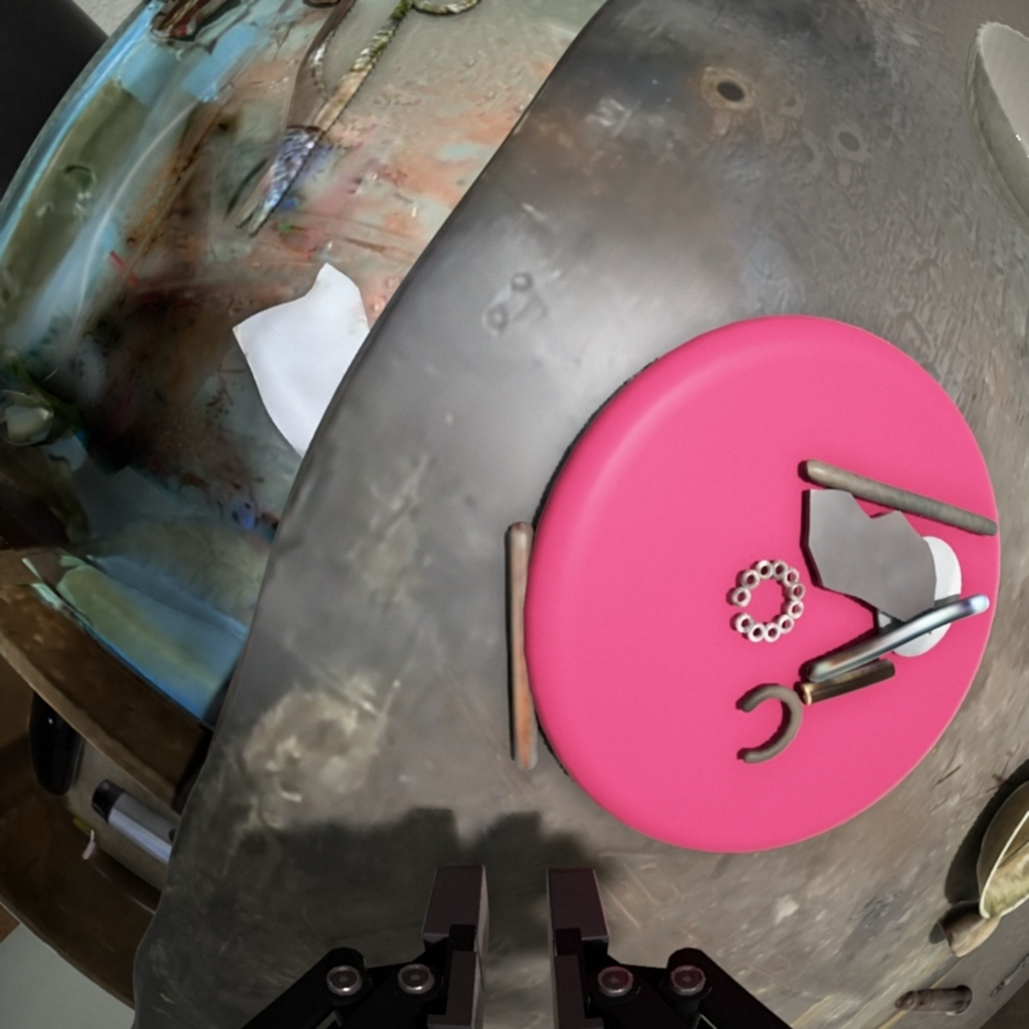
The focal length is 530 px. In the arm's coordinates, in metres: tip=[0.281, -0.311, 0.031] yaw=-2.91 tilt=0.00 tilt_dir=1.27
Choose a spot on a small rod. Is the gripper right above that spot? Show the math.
Small rod: at (521, 710)
Spot straight below the gripper: (516, 809)
Offset right in the image: about 0.001 m
Offset up in the image: about 0.029 m
Image right, in the arm's axes = (cos(yaw), sin(yaw)) = (cos(-2.91), sin(-2.91)) = (-0.973, -0.230)
Image up, in the arm's axes = (-sin(yaw), cos(yaw)) = (0.230, -0.973)
Move = offset right * image right + offset up * image up = 0.001 * (-0.973, -0.230) + 0.029 * (0.230, -0.973) = (0.006, -0.028) m
New position = tip + move = (0.281, -0.311) + (0.006, -0.028) = (0.287, -0.339) m
Length of the move = sqrt(0.006^2 + (-0.028)^2) = 0.029 m
Lined up (within 0.02 m)? 0.029 >= 0.02, so no
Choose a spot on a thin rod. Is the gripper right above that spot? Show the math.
Thin rod: at (937, 506)
Spot straight below the gripper: (516, 809)
Offset right in the image: about 0.091 m
Offset up in the image: about 0.070 m
Image right, in the arm's axes = (cos(yaw), sin(yaw)) = (cos(-2.91), sin(-2.91)) = (-0.973, -0.230)
Image up, in the arm's axes = (-sin(yaw), cos(yaw)) = (0.230, -0.973)
Move = offset right * image right + offset up * image up = 0.091 * (-0.973, -0.230) + 0.070 * (0.230, -0.973) = (-0.072, -0.089) m
New position = tip + move = (0.281, -0.311) + (-0.072, -0.089) = (0.209, -0.400) m
Length of the move = sqrt((-0.072)^2 + (-0.089)^2) = 0.114 m
Lined up (within 0.02 m)? 0.114 >= 0.02, so no
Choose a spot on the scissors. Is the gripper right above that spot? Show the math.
Scissors: at (317, 114)
Spot straight below the gripper: (516, 809)
Offset right in the image: about -0.088 m
Offset up in the image: about 0.237 m
Image right, in the arm's axes = (cos(yaw), sin(yaw)) = (cos(-2.91), sin(-2.91)) = (-0.973, -0.230)
Image up, in the arm's axes = (-sin(yaw), cos(yaw)) = (0.230, -0.973)
Move = offset right * image right + offset up * image up = -0.088 * (-0.973, -0.230) + 0.237 * (0.230, -0.973) = (0.140, -0.210) m
New position = tip + move = (0.281, -0.311) + (0.140, -0.210) = (0.421, -0.521) m
Length of the move = sqrt(0.140^2 + (-0.210)^2) = 0.252 m
Lined up (within 0.02 m)? 0.252 >= 0.02, so no
